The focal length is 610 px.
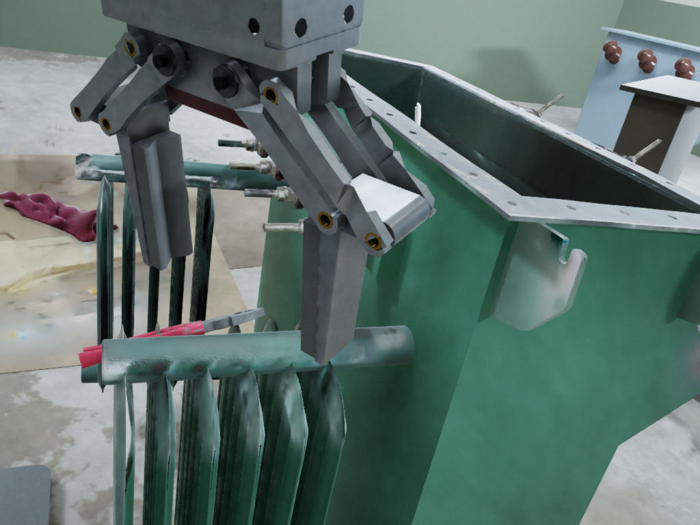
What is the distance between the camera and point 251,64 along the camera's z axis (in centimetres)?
19.0

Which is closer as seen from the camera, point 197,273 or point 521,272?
point 521,272

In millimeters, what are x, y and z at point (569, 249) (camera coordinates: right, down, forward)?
(219, -13, 612)

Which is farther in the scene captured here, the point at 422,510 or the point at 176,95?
the point at 422,510

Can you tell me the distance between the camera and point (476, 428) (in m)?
0.701

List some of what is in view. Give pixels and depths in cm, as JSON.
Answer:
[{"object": "green radiator fins", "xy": [265, 463], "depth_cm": 75.7}, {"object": "maroon rag", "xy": [80, 225], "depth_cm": 205.7}]

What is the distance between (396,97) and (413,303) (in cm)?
69.0

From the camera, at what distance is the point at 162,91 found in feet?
0.846

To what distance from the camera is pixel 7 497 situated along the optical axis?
1.118 meters

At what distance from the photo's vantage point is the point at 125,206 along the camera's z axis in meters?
1.037

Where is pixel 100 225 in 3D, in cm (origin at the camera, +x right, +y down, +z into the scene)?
(-42.0, -6.2, 103.3)

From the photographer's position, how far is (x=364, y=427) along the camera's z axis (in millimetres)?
874

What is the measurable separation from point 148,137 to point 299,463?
47.8 centimetres

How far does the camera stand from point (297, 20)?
17.0 centimetres

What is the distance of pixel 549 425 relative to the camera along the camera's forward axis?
2.455 feet

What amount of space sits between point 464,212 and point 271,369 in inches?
10.59

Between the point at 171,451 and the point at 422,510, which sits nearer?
the point at 171,451

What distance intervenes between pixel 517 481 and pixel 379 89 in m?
0.821
